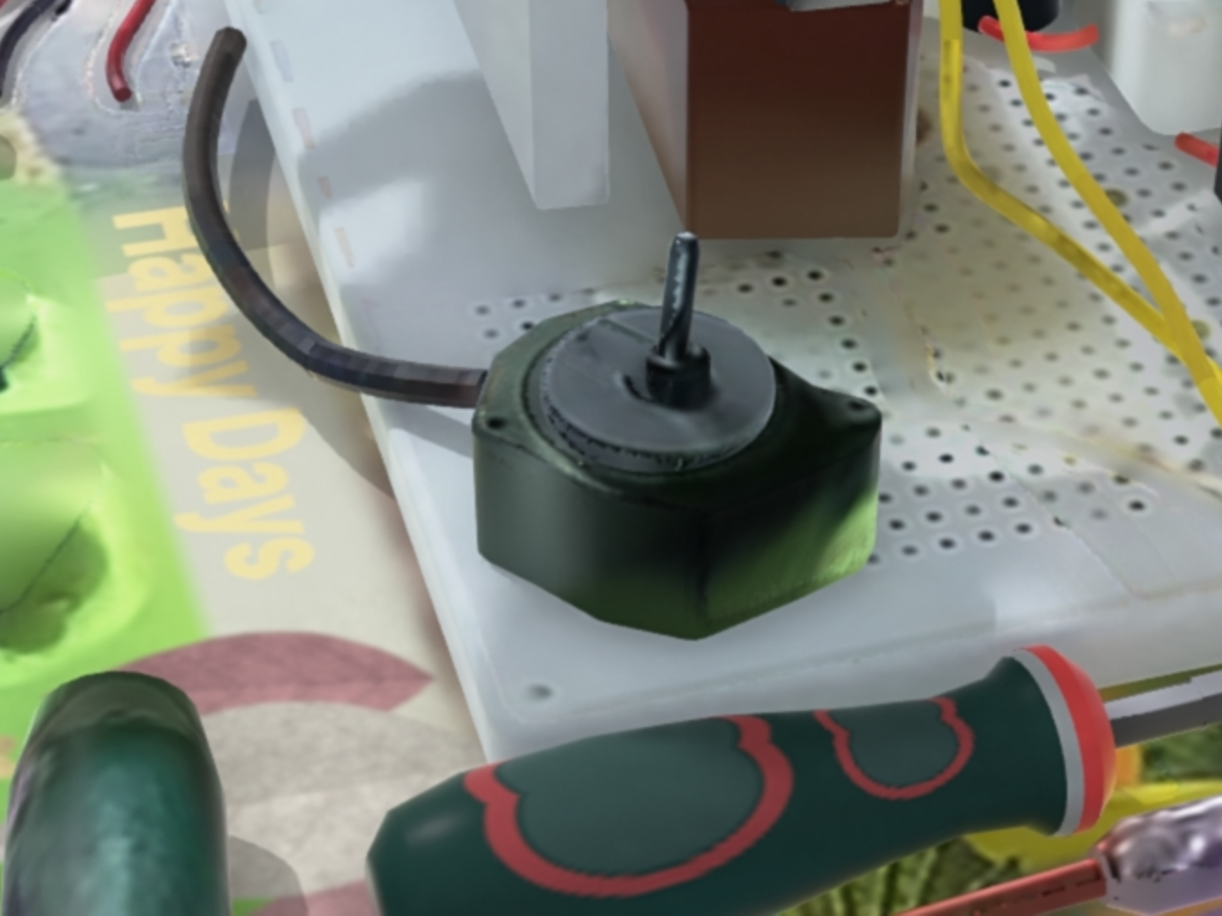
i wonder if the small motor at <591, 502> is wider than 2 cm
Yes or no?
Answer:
yes
